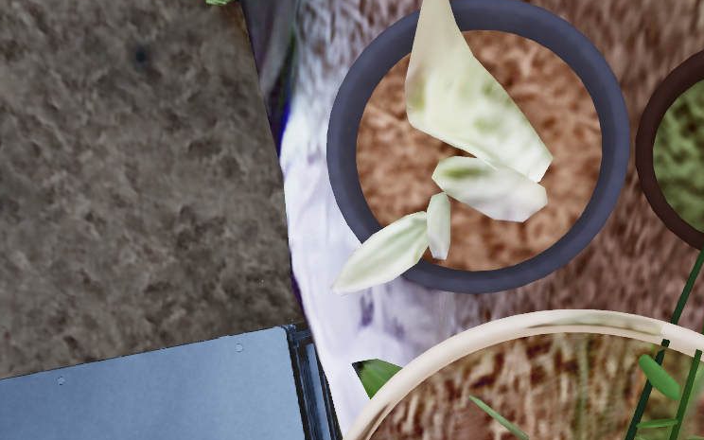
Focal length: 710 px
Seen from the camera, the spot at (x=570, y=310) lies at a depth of 24.3 centimetres.
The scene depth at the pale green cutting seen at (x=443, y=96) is 31.9 centimetres.
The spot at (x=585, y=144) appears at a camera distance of 31.6 centimetres.
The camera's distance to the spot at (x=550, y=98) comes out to 32.1 centimetres.
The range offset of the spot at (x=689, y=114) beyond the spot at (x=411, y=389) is 6.0 centimetres.
